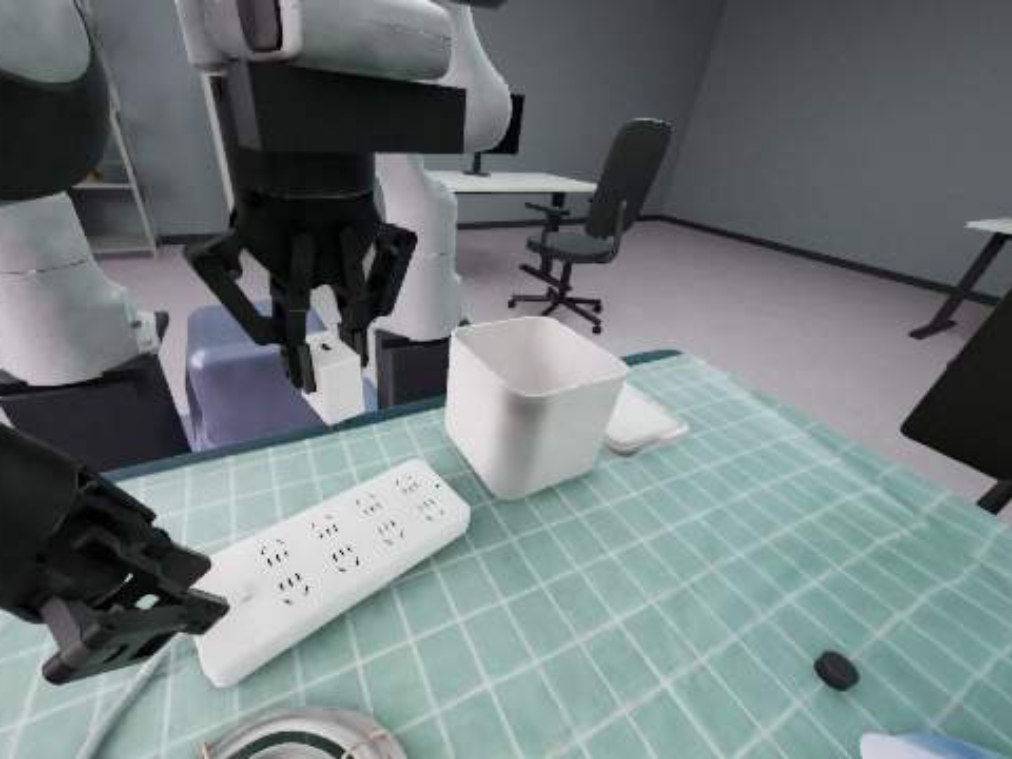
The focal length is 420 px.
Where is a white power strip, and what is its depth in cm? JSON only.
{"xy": [313, 568], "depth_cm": 32.5}
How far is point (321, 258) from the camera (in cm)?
24.1
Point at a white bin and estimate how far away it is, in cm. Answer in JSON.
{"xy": [532, 399], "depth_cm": 35.9}
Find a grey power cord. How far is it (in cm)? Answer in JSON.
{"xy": [108, 717], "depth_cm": 25.5}
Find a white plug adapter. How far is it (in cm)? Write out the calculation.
Position in the image: (338, 401)
Endpoints: (328, 331), (335, 431)
Apparent size = √((335 - 328)² + (431 - 331)²) = 100 px
Actual size ≈ 7.2 cm
Distance = focal length × actual size / apparent size = 420 × 7.2 / 100 = 30.2 cm
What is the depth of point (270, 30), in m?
0.138
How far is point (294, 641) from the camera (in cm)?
29.9
